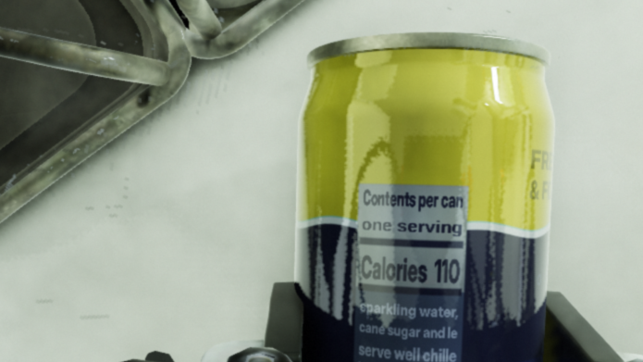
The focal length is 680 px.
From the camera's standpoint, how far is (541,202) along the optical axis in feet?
0.455

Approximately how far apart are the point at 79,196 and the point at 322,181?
11.1 cm

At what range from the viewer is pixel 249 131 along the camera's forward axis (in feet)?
0.692

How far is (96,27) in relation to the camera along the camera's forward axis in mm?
230

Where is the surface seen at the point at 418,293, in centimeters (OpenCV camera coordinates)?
(1.8, 2.1, 12.8)

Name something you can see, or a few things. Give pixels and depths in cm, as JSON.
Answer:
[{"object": "stove grate", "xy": [210, 40], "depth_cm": 20.4}]

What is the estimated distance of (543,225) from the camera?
140mm

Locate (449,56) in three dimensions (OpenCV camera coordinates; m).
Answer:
(0.024, -0.023, 0.131)

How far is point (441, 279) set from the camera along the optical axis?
0.128 metres

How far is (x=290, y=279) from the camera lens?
0.211 meters

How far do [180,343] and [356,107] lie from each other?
0.118 m

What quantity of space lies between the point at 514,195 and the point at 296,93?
0.093 m

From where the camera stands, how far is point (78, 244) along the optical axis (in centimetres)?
21.9

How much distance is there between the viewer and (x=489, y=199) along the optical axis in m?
0.130

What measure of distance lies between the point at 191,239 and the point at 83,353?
0.054 metres
